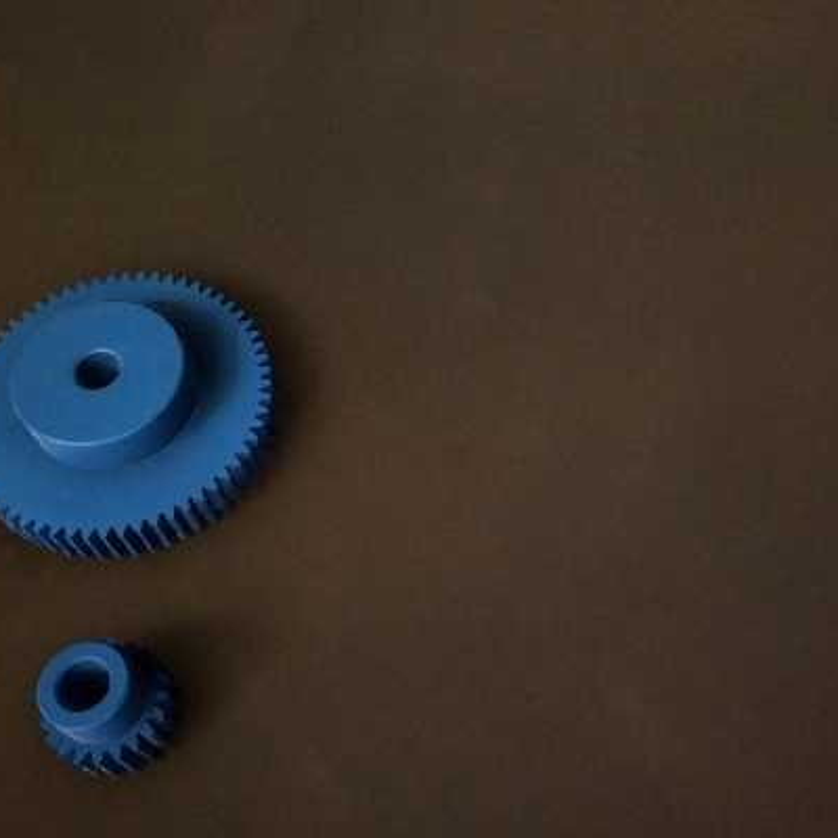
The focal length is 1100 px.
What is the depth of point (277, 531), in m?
0.220
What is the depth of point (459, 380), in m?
0.237
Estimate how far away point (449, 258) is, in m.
0.253
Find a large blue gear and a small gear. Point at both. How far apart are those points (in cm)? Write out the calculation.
Large blue gear: pixel (149, 394), depth ≈ 21.0 cm
Small gear: pixel (105, 713), depth ≈ 18.1 cm
Difference across the image ≈ 5.3 cm
Depth difference = 21.0 - 18.1 = 2.9 cm
Total distance = sqrt(difference across the image^2 + depth difference^2) = sqrt(5.3^2 + 2.9^2) = 6.0 cm
